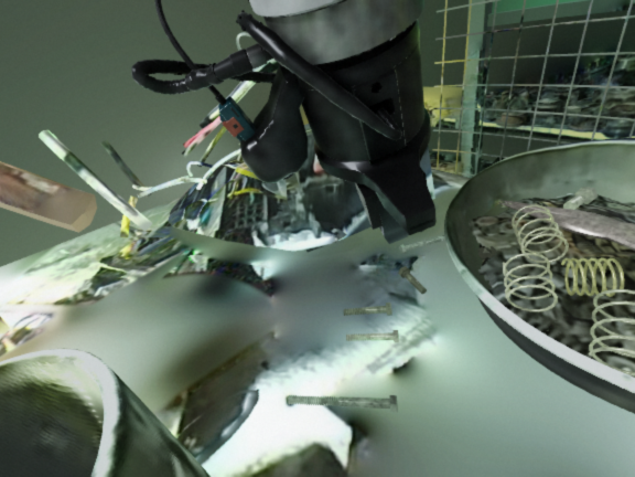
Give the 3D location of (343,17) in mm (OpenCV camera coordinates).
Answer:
(10, -89, 134)

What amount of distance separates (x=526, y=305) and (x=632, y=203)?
0.565 feet

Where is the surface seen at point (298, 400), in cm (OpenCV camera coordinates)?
(-1.3, 10.2, 21.1)

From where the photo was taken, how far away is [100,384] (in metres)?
0.09

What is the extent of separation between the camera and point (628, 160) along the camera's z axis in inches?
11.39

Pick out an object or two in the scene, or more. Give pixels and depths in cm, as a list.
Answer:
- large metal bowl (628, 173): 29.2 cm
- coil spring (604, 349): 16.0 cm

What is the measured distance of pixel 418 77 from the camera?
0.17m

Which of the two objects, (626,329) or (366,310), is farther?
(366,310)

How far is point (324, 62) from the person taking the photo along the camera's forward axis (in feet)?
0.49

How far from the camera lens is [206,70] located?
6.60 inches

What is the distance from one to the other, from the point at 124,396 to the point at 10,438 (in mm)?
66

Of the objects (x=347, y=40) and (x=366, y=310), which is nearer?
(x=347, y=40)

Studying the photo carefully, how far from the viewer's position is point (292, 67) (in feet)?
0.50

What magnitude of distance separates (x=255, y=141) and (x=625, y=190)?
31.6 cm

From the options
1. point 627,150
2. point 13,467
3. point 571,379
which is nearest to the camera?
point 13,467

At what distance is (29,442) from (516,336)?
22.5 cm

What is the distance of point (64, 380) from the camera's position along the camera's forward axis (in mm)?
107

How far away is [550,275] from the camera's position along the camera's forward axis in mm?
198
